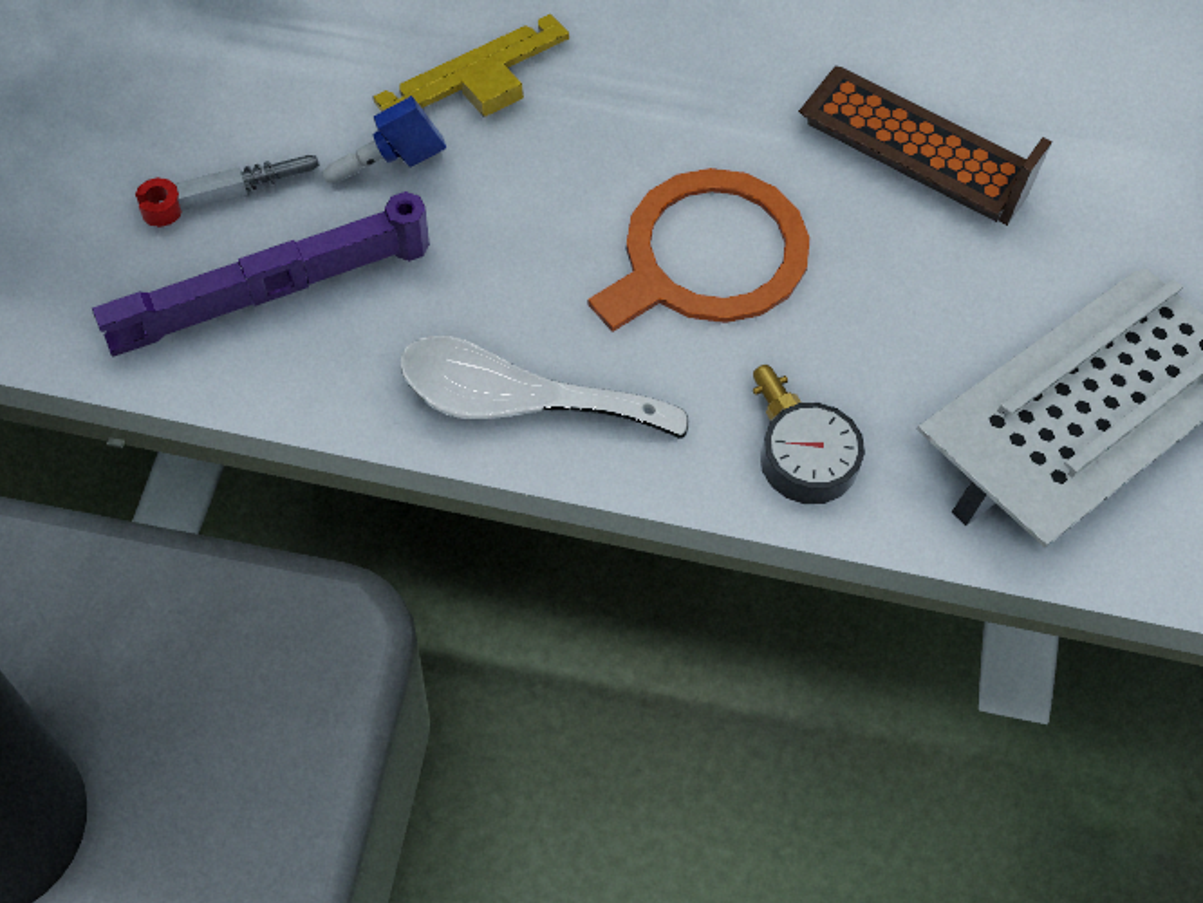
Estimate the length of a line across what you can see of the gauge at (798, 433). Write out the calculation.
Real span ≈ 4.3 cm
Opposite edges: (769, 481), (818, 403)
Apparent span = √((818 - 769)² + (481 - 403)²) = 92 px
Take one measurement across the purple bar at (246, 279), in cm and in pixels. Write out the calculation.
Real span ≈ 16.0 cm
Opposite edges: (99, 328), (426, 220)
Apparent span = √((426 - 99)² + (328 - 220)²) = 344 px
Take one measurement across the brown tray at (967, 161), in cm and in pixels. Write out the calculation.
Real span ≈ 12.0 cm
Opposite edges: (823, 81), (1032, 185)
Apparent span = √((1032 - 823)² + (185 - 81)²) = 233 px
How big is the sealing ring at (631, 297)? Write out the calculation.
Real span ≈ 8.9 cm
Opposite edges: (626, 252), (809, 238)
Apparent span = √((809 - 626)² + (252 - 238)²) = 184 px
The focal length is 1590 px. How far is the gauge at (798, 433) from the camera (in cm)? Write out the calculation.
Depth = focal length × real span / apparent span = 1590 × 4.3 / 92 = 74.3 cm
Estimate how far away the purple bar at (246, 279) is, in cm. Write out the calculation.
Depth = focal length × real span / apparent span = 1590 × 16.0 / 344 = 74.0 cm
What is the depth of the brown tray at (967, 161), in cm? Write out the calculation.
Depth = focal length × real span / apparent span = 1590 × 12.0 / 233 = 81.9 cm
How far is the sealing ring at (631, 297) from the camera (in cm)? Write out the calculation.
Depth = focal length × real span / apparent span = 1590 × 8.9 / 184 = 76.9 cm
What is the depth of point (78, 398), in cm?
74.0
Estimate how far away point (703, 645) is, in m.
1.338
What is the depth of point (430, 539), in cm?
139.1
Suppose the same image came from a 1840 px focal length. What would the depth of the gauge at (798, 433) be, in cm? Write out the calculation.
Depth = focal length × real span / apparent span = 1840 × 4.3 / 92 = 86.0 cm
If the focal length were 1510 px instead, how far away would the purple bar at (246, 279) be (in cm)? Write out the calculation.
Depth = focal length × real span / apparent span = 1510 × 16.0 / 344 = 70.2 cm
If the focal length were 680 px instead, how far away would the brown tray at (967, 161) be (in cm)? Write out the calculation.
Depth = focal length × real span / apparent span = 680 × 12.0 / 233 = 35.0 cm
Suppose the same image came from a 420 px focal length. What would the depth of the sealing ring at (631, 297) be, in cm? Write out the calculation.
Depth = focal length × real span / apparent span = 420 × 8.9 / 184 = 20.3 cm
